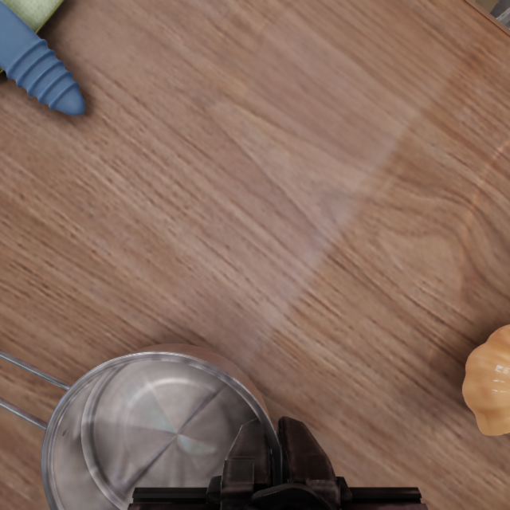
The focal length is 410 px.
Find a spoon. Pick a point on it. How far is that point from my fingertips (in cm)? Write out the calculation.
Where the fingertips would meet: pixel (273, 443), depth ≈ 18.7 cm
Spoon: pixel (41, 65), depth ≈ 18.9 cm
Ahead = object depth − fingertip depth = 18.9 − 18.7 = 0.2 cm
Right of the fingertips ≈ -10.6 cm
Down from the fingertips ≈ -17.2 cm
Distance = √(ahead² + right² + down²) = √(0.2² + (-10.6)² + (-17.2)²) = 20.2 cm
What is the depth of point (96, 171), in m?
0.21
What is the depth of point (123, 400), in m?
0.19
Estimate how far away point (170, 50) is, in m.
0.20
